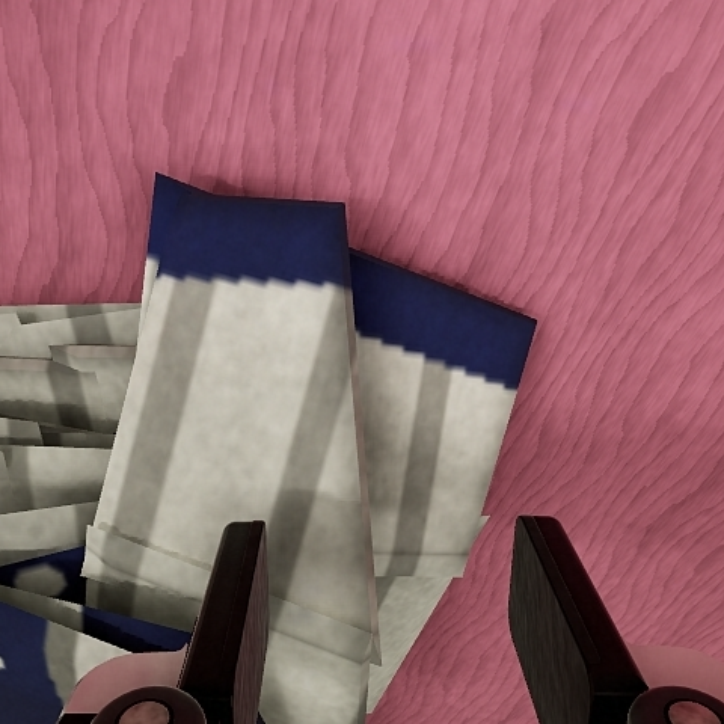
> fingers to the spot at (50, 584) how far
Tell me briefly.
Around 2.5 inches, I'd say.
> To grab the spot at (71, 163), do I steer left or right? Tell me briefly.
Looks like left.
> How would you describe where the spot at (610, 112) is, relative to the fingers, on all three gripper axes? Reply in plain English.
To get to the spot at (610, 112): 1.5 inches to the right, 2.8 inches up and 1.2 inches forward.
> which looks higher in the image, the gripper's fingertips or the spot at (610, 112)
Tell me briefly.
The spot at (610, 112) is higher in the image.
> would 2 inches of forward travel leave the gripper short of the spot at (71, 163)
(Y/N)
N
